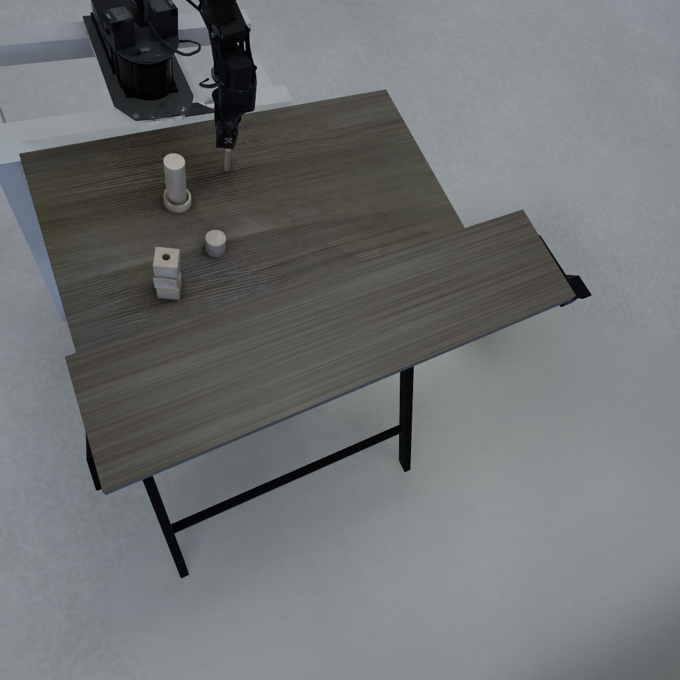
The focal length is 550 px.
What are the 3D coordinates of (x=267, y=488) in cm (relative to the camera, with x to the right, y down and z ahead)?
(-16.8, 34.6, 128.4)

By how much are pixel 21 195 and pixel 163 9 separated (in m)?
0.43

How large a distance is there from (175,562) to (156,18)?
1.07m

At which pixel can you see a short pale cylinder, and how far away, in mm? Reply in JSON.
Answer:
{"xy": [214, 238], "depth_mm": 796}

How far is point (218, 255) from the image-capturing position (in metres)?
0.81

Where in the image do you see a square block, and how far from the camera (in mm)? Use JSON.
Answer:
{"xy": [164, 265], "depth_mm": 700}

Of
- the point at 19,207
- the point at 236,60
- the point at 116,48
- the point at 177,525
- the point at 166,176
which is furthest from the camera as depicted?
the point at 177,525

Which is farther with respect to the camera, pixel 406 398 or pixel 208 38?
pixel 406 398

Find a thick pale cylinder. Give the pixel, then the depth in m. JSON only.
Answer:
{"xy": [178, 192], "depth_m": 0.803}

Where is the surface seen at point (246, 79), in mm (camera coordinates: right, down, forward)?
(-118, -327, 691)

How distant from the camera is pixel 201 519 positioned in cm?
122.5

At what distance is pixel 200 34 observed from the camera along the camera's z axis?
103.2 centimetres

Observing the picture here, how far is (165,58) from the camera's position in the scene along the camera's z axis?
851mm

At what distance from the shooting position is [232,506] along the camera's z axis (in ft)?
4.10

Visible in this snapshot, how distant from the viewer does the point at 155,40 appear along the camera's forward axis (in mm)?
861

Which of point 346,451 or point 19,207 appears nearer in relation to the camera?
point 19,207

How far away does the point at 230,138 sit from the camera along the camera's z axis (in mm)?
749

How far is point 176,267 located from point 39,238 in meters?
0.60

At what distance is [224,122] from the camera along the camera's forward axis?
2.408 feet

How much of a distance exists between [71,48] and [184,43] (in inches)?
7.82
